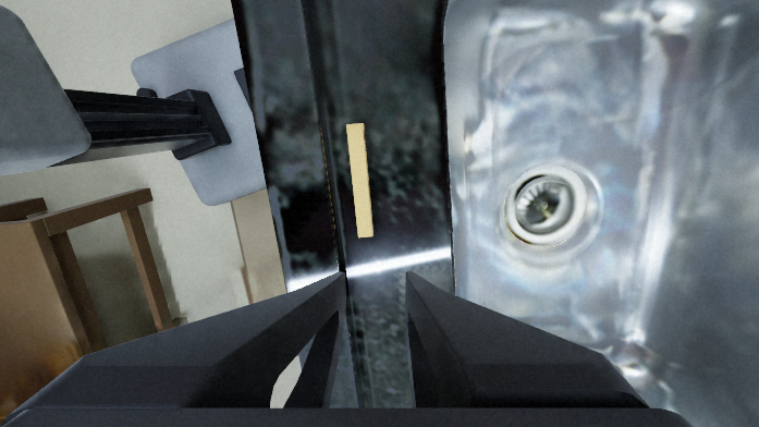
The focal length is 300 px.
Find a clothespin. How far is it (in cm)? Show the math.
Location: (356, 136)
Endpoints: (354, 124), (366, 237)
Span in the image = √((366 − 354)² + (237 − 124)²) = 114 px
Physical span ≈ 7.8 cm
Distance from the camera = focal length × physical span / span in the image = 300 × 7.8 / 114 = 20.5 cm
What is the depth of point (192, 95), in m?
0.770
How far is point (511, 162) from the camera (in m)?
0.378
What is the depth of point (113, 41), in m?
0.987
